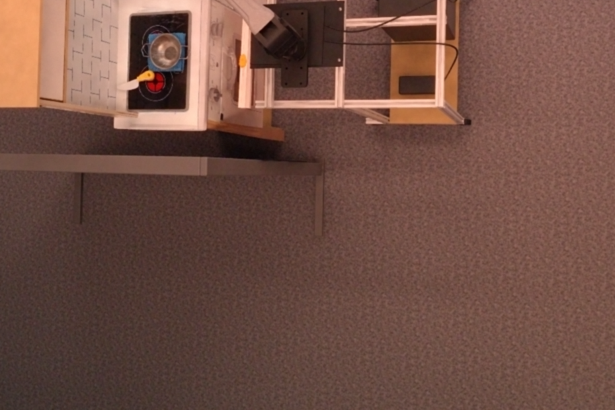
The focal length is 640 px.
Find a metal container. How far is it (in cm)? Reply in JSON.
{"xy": [170, 53], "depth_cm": 176.6}
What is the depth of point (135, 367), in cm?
250.9
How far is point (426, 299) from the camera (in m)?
2.206
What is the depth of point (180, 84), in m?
1.765
